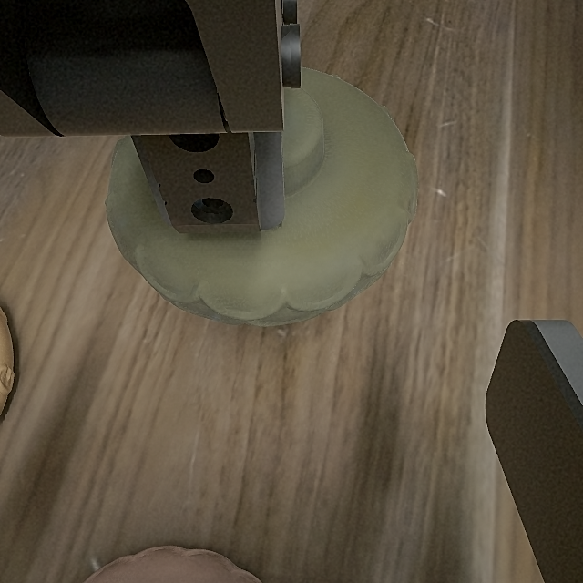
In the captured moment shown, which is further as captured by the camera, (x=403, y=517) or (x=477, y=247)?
(x=477, y=247)

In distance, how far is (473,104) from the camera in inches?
9.88

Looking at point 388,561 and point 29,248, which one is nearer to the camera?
point 388,561

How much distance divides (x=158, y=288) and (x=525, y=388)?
6.7 centimetres

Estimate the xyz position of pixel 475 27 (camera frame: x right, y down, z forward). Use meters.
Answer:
(0.096, -0.137, 0.277)

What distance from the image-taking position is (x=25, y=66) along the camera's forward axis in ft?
0.133

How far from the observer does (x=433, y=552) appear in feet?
0.530

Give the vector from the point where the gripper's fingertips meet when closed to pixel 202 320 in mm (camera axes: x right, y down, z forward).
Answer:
(-22, 3, 112)

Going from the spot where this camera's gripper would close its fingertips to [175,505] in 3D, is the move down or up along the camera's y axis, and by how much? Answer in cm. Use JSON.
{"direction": "down", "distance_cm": 6.0}

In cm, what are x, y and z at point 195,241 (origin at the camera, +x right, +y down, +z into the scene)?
(-1.8, -0.9, 9.9)

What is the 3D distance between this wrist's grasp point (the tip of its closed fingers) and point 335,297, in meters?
0.026

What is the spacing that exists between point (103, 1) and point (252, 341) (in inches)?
6.28

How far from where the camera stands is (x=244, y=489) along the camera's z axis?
0.170m

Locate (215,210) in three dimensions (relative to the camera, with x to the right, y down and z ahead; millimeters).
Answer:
(-12, -13, 86)

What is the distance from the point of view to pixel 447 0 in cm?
28.8

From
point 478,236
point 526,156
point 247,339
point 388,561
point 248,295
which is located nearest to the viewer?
point 248,295

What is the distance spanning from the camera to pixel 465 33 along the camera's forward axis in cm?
27.5

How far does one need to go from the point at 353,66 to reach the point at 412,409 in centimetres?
17.2

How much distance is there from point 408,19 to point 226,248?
0.238 metres

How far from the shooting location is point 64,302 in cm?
20.1

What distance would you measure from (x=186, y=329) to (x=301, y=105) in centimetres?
11.4

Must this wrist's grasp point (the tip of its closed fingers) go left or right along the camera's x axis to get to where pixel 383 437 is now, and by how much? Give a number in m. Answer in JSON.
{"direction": "right", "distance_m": 0.042}

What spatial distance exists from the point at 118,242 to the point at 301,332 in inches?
3.89

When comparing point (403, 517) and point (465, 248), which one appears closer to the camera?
point (403, 517)

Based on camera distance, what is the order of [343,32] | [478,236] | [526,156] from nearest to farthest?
[478,236] → [526,156] → [343,32]

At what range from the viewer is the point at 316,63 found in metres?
0.264

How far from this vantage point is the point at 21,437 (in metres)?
0.178
